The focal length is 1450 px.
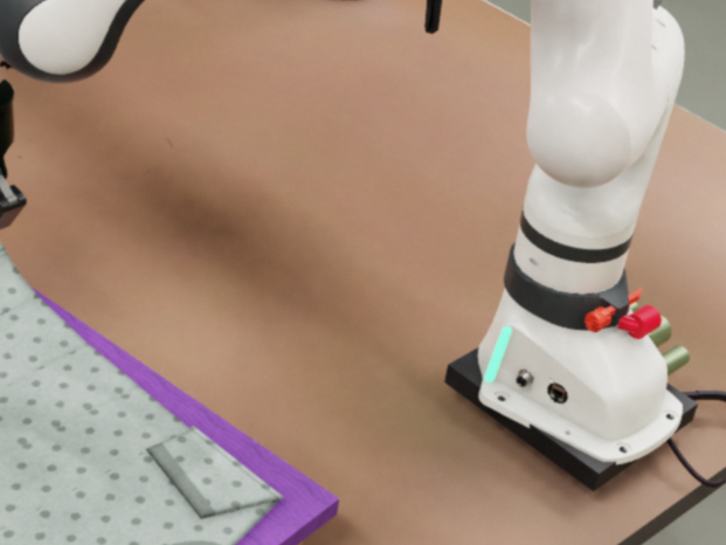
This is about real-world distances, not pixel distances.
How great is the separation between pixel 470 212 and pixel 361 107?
0.890 feet

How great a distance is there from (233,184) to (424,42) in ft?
1.66

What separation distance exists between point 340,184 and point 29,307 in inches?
20.77

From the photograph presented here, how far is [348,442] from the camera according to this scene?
1459mm

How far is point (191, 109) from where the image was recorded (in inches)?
76.50

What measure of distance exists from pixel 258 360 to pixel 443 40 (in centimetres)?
81.9

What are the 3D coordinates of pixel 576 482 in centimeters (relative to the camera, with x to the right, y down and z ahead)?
(21.6, 21.2, 145.0)

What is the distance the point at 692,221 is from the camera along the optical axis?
73.59 inches

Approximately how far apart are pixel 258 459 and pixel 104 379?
17.3cm

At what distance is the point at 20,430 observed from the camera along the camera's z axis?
4.277ft

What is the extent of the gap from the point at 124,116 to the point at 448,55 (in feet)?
1.69

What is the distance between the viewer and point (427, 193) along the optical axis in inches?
72.72

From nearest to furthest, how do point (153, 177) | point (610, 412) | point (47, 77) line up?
point (47, 77)
point (610, 412)
point (153, 177)

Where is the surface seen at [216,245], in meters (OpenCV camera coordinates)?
(-0.171, -0.032, 1.704)

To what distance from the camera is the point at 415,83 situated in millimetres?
2075

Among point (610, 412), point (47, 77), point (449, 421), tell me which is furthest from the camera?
point (449, 421)

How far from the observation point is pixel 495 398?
146.3cm

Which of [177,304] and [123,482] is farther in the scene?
[177,304]

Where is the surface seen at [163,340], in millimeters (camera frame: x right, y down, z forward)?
(-213, 73, 1553)

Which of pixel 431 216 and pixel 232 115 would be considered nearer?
pixel 431 216

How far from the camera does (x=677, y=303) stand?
171.9 centimetres

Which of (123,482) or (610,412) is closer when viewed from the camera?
(123,482)

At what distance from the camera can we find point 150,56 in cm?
204.4
